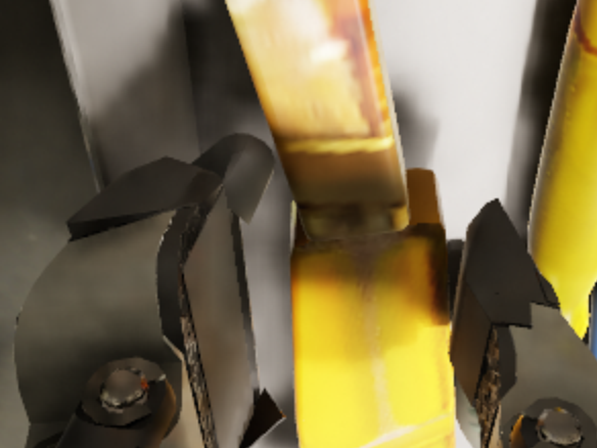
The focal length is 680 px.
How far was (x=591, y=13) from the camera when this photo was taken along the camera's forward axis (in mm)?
105

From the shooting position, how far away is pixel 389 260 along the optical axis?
0.12 metres

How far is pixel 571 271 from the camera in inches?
5.41

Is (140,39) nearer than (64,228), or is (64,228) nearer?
(140,39)

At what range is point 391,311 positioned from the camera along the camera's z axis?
4.90 inches

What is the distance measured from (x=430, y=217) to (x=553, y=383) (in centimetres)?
3.3

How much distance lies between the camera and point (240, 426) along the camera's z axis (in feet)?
0.40

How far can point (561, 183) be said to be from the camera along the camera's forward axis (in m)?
0.13

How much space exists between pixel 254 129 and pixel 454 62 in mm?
43

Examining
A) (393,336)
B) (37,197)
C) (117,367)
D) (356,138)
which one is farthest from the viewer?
(37,197)

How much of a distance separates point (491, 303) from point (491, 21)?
54 millimetres

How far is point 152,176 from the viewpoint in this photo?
0.09 m

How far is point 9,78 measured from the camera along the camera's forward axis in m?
0.14

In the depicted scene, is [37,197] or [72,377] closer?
[72,377]

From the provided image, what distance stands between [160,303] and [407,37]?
72 millimetres

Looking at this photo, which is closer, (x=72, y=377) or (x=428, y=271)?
(x=72, y=377)

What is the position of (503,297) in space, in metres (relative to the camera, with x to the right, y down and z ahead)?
(0.032, 0.011, 0.104)

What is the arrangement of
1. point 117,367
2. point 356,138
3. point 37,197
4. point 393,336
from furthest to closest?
point 37,197 > point 393,336 > point 356,138 > point 117,367

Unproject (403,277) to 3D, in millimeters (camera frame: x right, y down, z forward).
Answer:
(19, 9, 119)

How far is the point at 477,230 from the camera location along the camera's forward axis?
117 millimetres

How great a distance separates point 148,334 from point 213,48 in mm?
67

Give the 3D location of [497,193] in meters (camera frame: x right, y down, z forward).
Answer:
(0.044, -0.007, 0.149)
